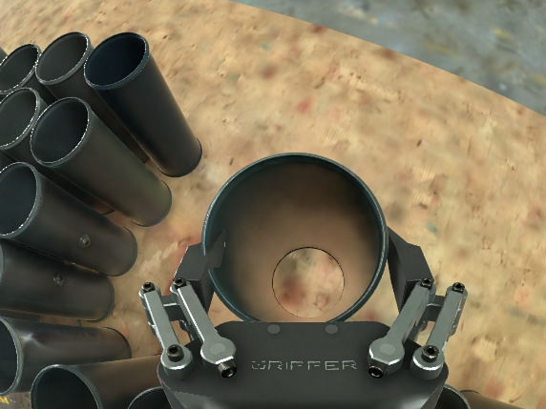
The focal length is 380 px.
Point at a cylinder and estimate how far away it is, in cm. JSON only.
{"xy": [282, 194], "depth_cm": 23.9}
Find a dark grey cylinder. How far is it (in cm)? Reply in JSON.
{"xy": [27, 271], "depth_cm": 33.8}
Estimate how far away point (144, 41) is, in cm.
40.1
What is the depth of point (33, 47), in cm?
42.5
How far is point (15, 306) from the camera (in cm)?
32.6
